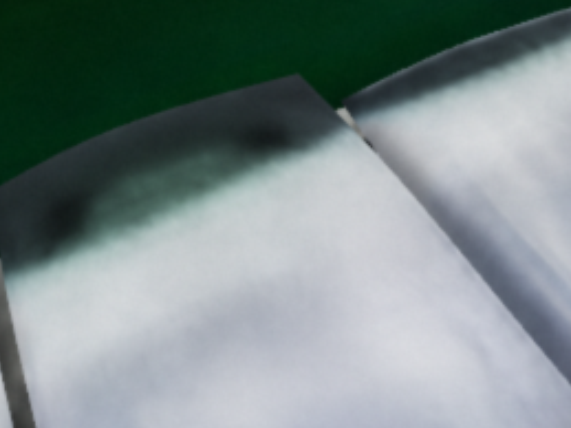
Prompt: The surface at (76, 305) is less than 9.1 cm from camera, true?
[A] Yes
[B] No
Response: [A]

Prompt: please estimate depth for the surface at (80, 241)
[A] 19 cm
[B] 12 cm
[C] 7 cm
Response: [C]

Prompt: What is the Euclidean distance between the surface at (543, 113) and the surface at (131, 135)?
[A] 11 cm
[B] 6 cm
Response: [B]

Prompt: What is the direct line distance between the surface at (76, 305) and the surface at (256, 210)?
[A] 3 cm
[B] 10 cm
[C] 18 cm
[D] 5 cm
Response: [A]

